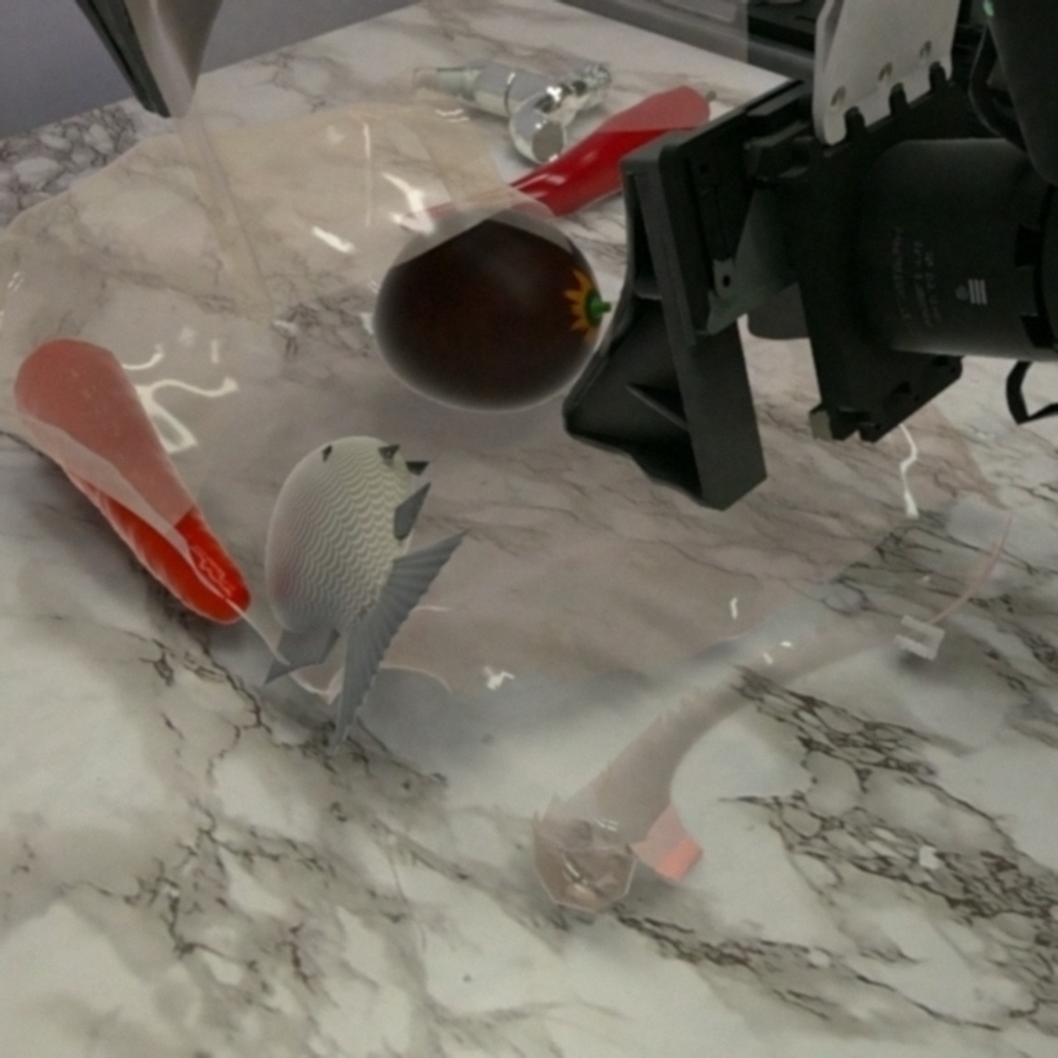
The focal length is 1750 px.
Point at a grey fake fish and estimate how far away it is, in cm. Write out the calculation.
Location: (339, 575)
Edges: (272, 681), (404, 460)
Size in the image = √((404 - 272)² + (681 - 460)²) = 257 px
Actual size ≈ 7.6 cm
Distance = focal length × actual size / size in the image = 1750 × 7.6 / 257 = 51.8 cm
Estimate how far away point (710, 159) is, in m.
0.444
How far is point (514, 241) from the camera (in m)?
0.617
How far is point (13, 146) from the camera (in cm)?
89.9
